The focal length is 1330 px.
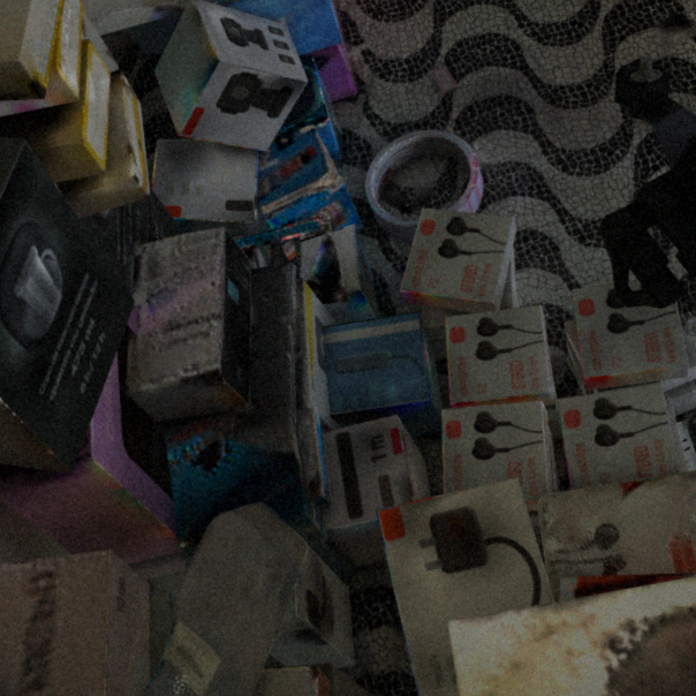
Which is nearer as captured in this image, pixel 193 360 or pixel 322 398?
pixel 193 360

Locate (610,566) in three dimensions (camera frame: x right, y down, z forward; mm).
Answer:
(172, 143, 877)

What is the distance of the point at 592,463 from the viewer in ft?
3.08

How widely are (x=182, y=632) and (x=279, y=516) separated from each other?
0.12 meters

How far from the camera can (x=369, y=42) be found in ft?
4.17

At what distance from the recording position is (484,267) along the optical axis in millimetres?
1027

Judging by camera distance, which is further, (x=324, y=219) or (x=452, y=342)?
(x=324, y=219)

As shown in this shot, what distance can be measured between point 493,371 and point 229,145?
1.053ft

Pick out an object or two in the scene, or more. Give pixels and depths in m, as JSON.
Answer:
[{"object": "white box", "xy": [205, 63], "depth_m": 1.045}]

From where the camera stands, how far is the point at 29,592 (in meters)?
0.84

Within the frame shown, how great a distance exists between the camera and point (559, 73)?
120.4 cm

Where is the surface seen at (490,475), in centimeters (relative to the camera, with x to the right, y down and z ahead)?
(10.1, 9.0, 94.9)

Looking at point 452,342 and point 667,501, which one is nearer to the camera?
point 667,501

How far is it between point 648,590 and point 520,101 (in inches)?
24.76

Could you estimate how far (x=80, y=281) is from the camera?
77.2 cm

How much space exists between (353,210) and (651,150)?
262mm

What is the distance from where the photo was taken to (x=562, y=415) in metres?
0.96

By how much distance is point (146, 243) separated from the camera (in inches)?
38.62
